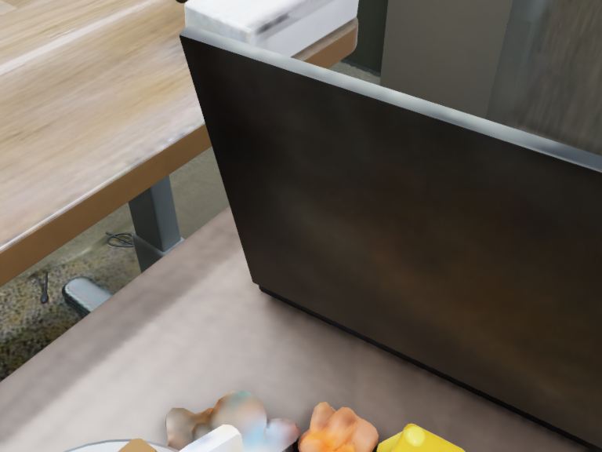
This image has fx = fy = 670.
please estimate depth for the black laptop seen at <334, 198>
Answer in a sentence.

The black laptop seen at <334, 198> appears at a camera distance of 12.9 in.

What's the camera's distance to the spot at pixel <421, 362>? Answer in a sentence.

From where the picture was taken, the spot at pixel <421, 362> is about 16.4 in away.

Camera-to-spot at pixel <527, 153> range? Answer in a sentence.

From where the picture was taken, the spot at pixel <527, 153> is about 9.4 in away.

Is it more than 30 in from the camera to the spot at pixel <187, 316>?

No.

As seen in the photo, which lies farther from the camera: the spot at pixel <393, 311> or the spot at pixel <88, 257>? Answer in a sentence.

Of the spot at pixel <393, 311> and the spot at pixel <88, 257>, the one with the larger depth is the spot at pixel <88, 257>.

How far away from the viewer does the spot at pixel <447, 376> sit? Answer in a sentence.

The z-distance from the camera to the spot at pixel <447, 376> is 16.7 in.

